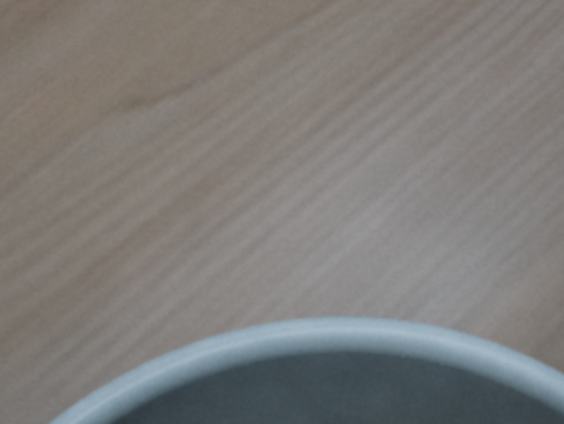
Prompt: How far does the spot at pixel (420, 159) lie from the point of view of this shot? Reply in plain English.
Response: In this image, the depth of the spot at pixel (420, 159) is roughly 20 cm.

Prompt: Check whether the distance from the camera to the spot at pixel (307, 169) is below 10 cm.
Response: nope

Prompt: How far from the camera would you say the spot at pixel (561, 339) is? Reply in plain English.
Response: Relative to the camera, the spot at pixel (561, 339) sits at a depth of 19 cm.

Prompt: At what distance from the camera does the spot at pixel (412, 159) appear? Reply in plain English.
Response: The camera sees the spot at pixel (412, 159) at a depth of 20 cm.

